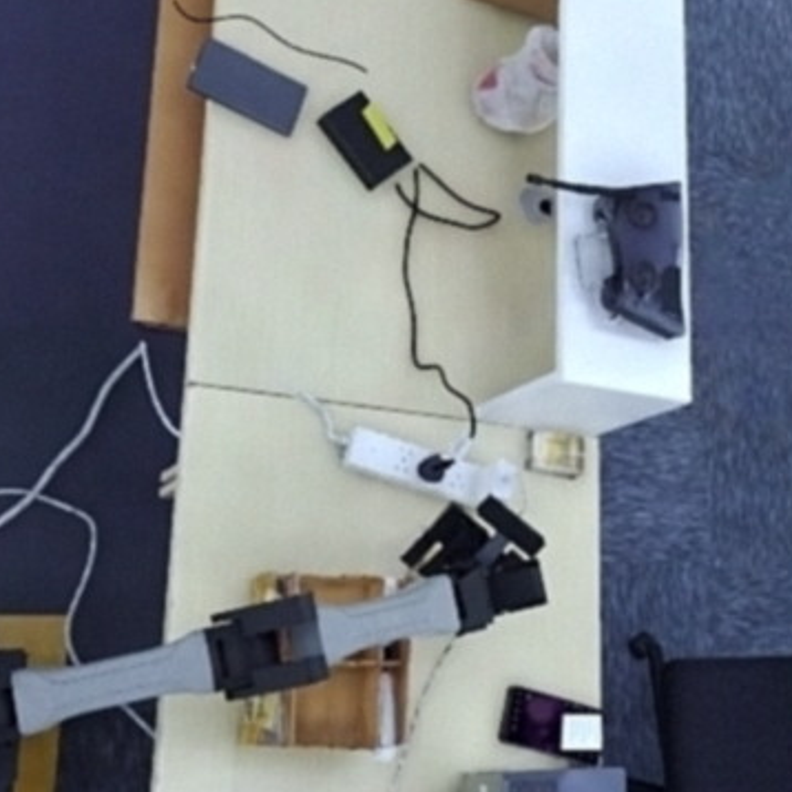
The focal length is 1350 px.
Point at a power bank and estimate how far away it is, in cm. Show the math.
Location: (268, 87)
Edge pixels: (197, 62), (298, 112)
Apparent span = √((298 − 197)² + (112 − 62)²) = 113 px
Physical span ≈ 14.6 cm
Depth = focal length × physical span / apparent span = 1350 × 14.6 / 113 = 174.4 cm
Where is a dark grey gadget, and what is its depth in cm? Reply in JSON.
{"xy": [624, 213], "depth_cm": 172.8}
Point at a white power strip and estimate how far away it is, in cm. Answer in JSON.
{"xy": [379, 456], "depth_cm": 177.2}
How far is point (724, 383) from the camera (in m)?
3.096
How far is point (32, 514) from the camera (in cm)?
224.8
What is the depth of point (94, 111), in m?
2.462
